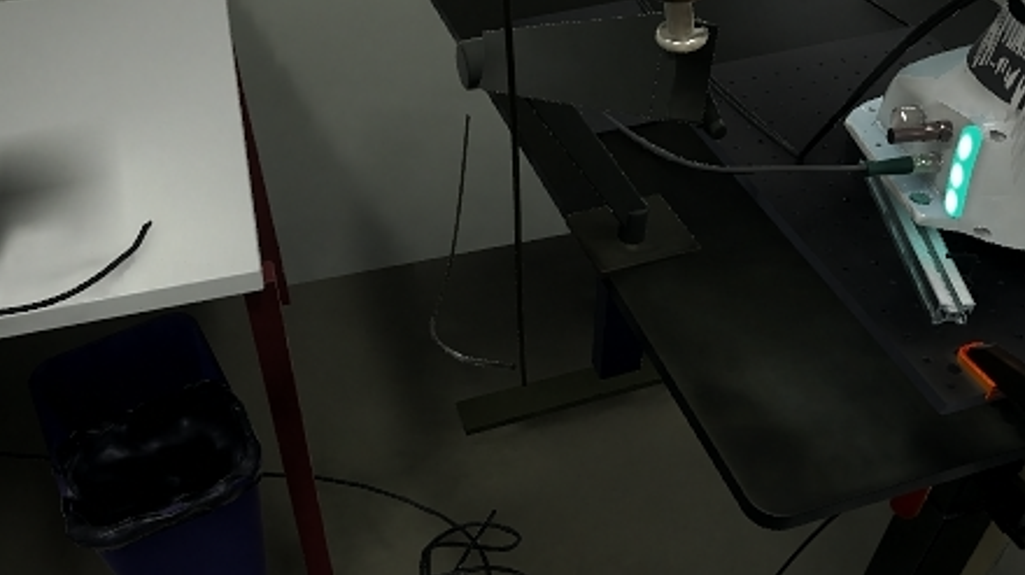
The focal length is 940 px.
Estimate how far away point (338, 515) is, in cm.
164.5
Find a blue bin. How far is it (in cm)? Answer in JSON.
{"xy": [150, 490], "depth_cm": 128.4}
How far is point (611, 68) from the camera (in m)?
0.400
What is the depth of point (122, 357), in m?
1.474
